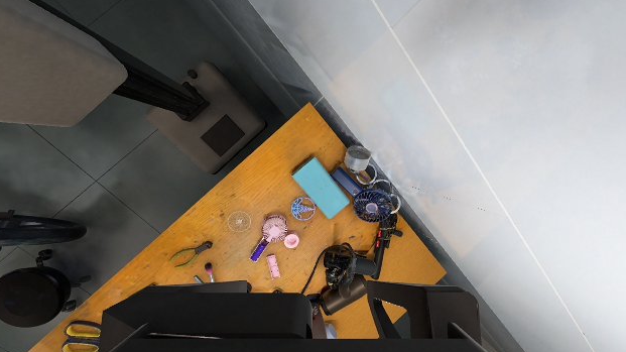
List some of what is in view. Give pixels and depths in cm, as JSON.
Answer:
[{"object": "green handled nippers", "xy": [202, 246], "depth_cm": 51.8}, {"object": "navy handheld fan", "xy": [364, 206], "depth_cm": 56.4}, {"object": "brown-grey hair dryer", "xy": [336, 302], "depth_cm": 56.5}, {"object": "blue yellow handled scissors", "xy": [69, 330], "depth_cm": 49.3}, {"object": "pink handheld fan", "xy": [275, 228], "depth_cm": 51.6}, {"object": "teal case", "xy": [324, 197], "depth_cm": 53.9}]

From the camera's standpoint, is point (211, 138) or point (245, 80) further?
point (245, 80)

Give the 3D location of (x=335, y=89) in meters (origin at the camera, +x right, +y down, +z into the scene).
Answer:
(0.047, -0.186, 0.415)

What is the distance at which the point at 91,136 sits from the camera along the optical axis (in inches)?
45.82

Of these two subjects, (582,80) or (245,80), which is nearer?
(582,80)

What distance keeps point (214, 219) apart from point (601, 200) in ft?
2.060

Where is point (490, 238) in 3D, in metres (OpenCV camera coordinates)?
(0.325, 0.114, 0.361)

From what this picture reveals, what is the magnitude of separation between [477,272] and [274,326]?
2.394 feet

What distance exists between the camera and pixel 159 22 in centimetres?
113.3

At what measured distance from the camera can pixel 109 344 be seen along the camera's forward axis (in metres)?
0.063

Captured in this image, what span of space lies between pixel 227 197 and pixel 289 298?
497 mm

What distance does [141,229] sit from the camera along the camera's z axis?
4.271 ft

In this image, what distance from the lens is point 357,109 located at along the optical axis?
403mm

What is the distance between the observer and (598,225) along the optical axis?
0.609 ft

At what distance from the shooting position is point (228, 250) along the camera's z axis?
0.541 m

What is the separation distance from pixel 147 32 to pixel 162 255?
1.353 metres

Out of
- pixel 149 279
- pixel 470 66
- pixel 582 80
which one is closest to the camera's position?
pixel 582 80

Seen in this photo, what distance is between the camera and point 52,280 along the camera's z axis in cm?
108.5
